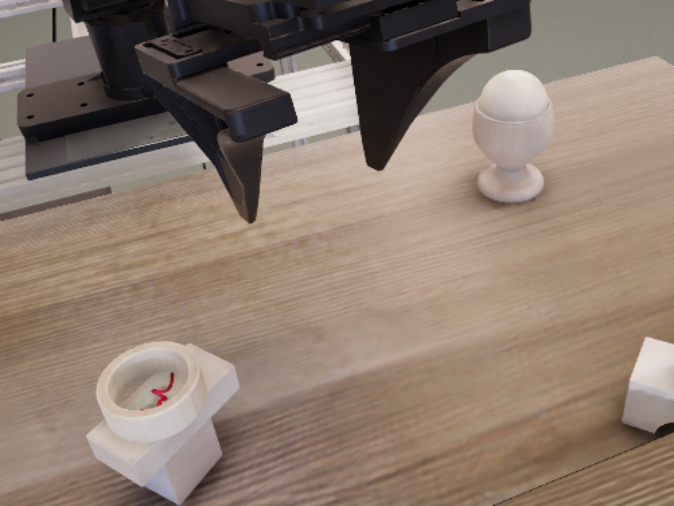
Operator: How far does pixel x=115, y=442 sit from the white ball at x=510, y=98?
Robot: approx 0.286 m
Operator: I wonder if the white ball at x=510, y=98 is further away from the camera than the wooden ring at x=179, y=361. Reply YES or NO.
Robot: YES.
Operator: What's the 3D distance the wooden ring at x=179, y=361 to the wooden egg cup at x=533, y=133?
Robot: 0.250 m or so.
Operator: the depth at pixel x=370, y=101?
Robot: Somewhere near 0.342 m.
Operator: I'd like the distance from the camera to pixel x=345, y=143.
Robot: Approximately 0.566 m.
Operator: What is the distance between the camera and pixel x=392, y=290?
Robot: I'd say 0.435 m.
